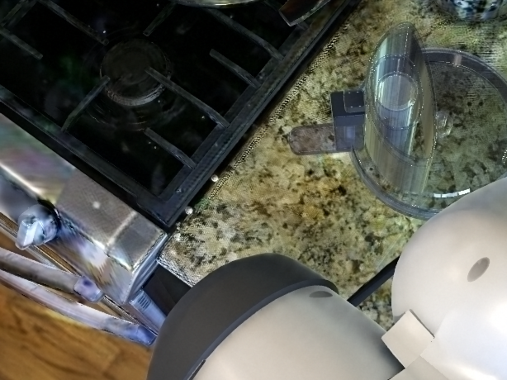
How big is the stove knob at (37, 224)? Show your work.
Actual size ~ 4.3 cm
Edges: (17, 234), (54, 216)
Size in the image = sqrt((54 - 17)**2 + (234 - 216)**2) = 41 px
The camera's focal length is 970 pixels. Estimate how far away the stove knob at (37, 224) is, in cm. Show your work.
Depth = focal length * actual size / size in the image = 970 * 4.3 / 41 = 101.7 cm
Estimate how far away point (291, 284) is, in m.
0.448
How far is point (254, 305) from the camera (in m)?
0.436
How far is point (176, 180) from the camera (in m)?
1.049
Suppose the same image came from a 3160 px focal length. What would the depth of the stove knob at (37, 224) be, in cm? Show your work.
Depth = focal length * actual size / size in the image = 3160 * 4.3 / 41 = 331.4 cm
